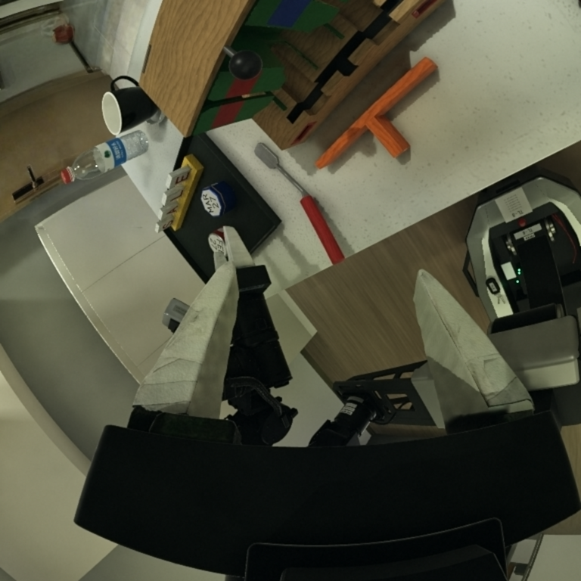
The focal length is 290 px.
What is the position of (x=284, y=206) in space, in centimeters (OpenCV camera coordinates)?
(-0.9, -12.9, 43.4)

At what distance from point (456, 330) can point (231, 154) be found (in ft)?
1.466

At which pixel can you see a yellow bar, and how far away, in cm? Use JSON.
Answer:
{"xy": [191, 184], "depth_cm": 50.6}

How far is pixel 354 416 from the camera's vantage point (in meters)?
0.521

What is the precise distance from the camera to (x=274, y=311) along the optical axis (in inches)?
77.07

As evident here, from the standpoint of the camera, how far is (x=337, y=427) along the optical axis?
0.519 metres

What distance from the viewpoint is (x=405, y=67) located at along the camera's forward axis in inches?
8.47

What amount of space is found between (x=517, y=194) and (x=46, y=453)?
2.254 meters

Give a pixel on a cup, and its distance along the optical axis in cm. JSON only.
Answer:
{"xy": [131, 113], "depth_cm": 39.8}

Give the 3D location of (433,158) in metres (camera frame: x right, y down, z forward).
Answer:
(0.151, -0.140, 0.261)

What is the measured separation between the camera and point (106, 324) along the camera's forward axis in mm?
1355

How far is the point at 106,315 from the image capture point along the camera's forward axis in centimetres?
136.6

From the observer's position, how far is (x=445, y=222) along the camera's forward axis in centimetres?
107.7

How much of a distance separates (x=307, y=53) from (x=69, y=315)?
1.940 meters

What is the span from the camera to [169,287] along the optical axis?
1613 mm

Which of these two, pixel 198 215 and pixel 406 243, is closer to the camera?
pixel 198 215

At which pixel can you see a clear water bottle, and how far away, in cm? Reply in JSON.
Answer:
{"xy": [100, 163], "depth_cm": 47.2}

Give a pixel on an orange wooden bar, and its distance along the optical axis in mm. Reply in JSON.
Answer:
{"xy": [392, 96], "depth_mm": 221}

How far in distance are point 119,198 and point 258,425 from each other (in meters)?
1.771

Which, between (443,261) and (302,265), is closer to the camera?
(302,265)

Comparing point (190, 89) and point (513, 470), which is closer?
point (513, 470)
